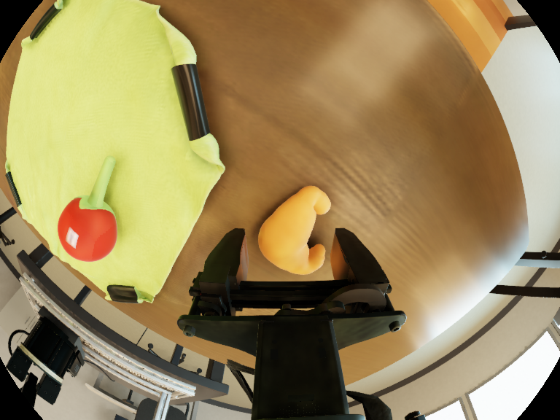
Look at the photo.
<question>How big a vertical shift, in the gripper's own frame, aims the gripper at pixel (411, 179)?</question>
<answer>Up: 41 mm.</answer>
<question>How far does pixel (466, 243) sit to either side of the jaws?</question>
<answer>Right: 180 mm.</answer>
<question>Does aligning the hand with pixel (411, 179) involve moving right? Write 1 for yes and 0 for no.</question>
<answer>1</answer>
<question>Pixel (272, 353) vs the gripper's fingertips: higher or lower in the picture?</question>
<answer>Lower.</answer>
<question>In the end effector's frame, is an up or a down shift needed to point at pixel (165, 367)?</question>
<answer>Down.</answer>
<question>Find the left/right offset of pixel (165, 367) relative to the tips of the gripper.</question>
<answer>Left: 201 mm.</answer>
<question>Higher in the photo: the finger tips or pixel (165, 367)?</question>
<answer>The finger tips.</answer>
